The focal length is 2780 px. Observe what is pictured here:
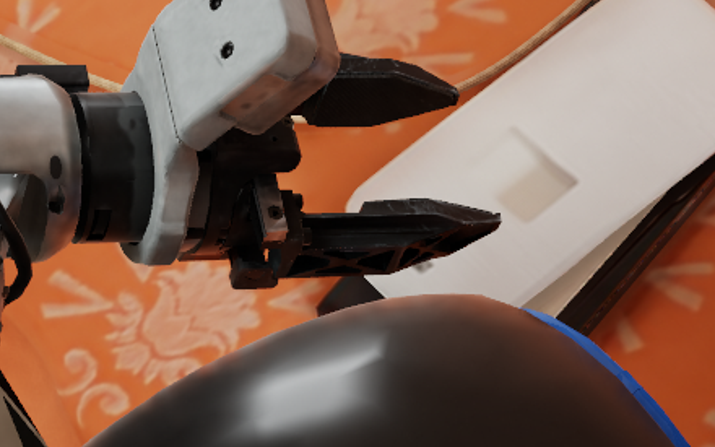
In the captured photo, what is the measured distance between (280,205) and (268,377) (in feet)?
1.310

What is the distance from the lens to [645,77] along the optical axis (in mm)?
1114

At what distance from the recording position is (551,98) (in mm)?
1111

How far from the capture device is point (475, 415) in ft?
1.587

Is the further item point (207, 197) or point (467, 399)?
point (207, 197)

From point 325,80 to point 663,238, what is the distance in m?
0.272

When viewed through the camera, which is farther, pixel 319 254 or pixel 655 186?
pixel 655 186

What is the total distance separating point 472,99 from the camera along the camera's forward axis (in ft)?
3.654

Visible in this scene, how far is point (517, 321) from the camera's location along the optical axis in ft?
1.711

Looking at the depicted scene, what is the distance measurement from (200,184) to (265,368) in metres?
0.397

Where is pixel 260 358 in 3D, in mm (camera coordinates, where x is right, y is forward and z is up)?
(-17, 498, -24)

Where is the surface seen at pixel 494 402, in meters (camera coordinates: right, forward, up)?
(0.024, 0.488, -0.031)

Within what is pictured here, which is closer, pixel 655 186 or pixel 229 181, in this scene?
pixel 229 181

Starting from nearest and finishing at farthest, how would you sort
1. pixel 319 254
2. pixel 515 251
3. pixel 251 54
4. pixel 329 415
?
pixel 329 415 → pixel 251 54 → pixel 319 254 → pixel 515 251

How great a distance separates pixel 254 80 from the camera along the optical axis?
2.762 ft

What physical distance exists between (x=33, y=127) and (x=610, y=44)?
1.079 ft

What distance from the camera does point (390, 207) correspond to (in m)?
0.904

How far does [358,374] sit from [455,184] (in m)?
0.606

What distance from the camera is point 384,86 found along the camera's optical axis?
94.5 centimetres

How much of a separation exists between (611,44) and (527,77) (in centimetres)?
3.8

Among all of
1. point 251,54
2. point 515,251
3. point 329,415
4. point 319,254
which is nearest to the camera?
point 329,415

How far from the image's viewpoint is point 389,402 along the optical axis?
482 mm

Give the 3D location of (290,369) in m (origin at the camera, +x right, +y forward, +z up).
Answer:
(-0.012, 0.491, -0.026)
